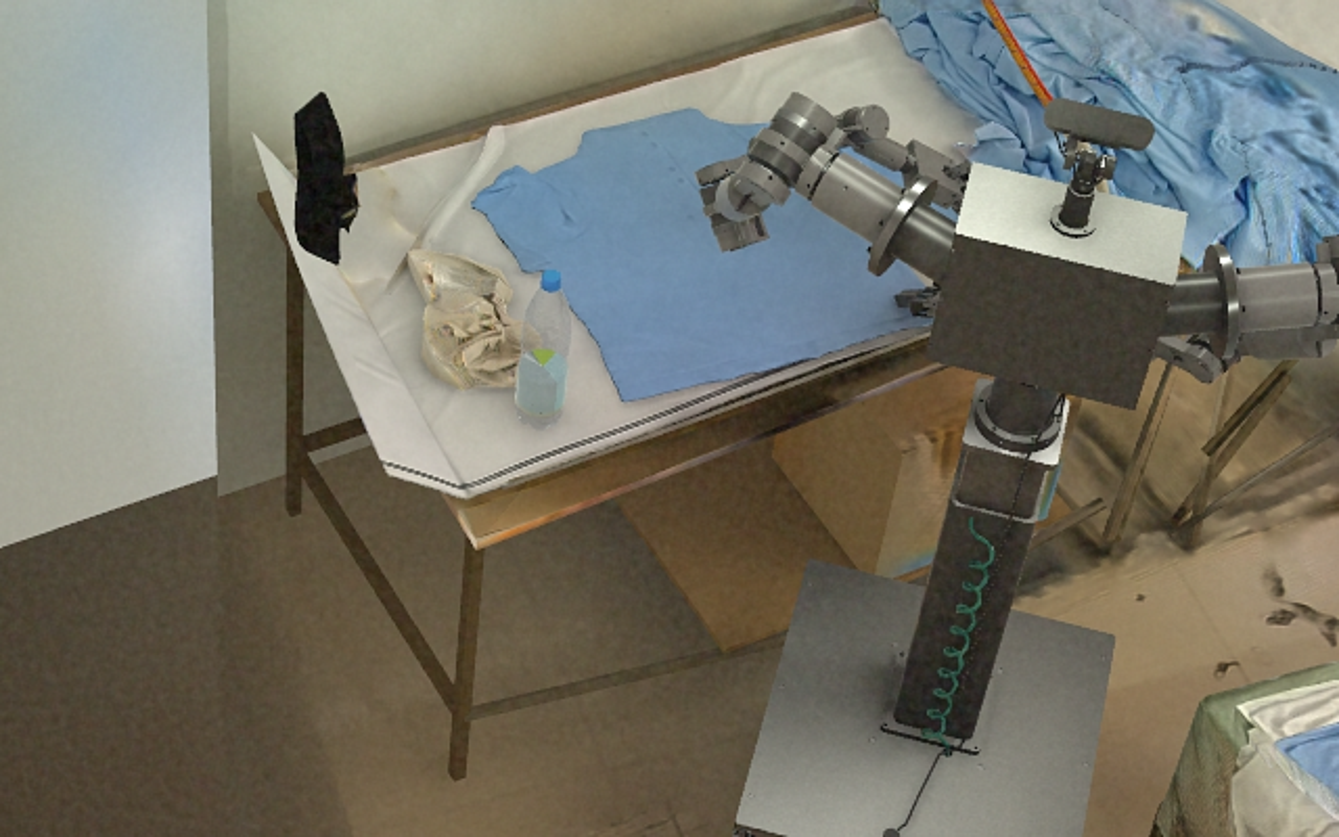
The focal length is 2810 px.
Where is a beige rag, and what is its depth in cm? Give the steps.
Location: (465, 312)
Opposite edges: (422, 325), (507, 312)
Size in pixels = √((507 − 422)² + (325 − 312)²) = 86 px
Physical size ≈ 15.0 cm
Distance = focal length × physical size ÷ size in pixels = 2810 × 15.0 ÷ 86 = 490.1 cm
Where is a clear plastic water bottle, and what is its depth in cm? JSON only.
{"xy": [542, 388], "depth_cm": 451.5}
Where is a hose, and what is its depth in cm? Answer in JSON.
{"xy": [990, 9], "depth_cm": 487.6}
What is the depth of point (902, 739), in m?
4.81
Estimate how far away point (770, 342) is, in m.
4.79
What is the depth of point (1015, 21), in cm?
526.1
